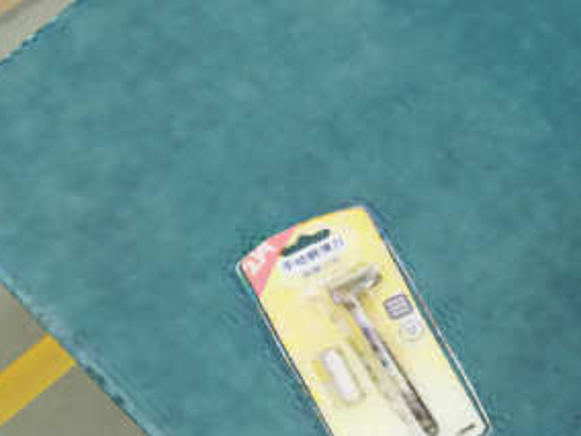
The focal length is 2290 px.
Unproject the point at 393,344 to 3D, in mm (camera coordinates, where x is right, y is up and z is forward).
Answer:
(71, -87, 1569)

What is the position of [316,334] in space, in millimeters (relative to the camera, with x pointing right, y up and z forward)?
(18, -80, 1573)

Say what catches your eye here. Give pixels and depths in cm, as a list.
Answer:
- razor [336,269]: 158.9 cm

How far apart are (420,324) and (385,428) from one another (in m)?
0.08

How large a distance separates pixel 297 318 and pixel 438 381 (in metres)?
0.11

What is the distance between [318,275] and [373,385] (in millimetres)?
88

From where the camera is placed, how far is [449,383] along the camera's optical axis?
1559 mm

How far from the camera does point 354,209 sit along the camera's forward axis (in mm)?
1605

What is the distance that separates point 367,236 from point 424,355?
0.310ft

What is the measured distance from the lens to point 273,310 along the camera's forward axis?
1.58 metres

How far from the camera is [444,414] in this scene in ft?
5.09

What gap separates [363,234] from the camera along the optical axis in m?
1.60

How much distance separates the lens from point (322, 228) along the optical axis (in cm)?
160.0

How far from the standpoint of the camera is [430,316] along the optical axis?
1.58 m

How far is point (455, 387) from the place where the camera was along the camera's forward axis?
1.56 meters
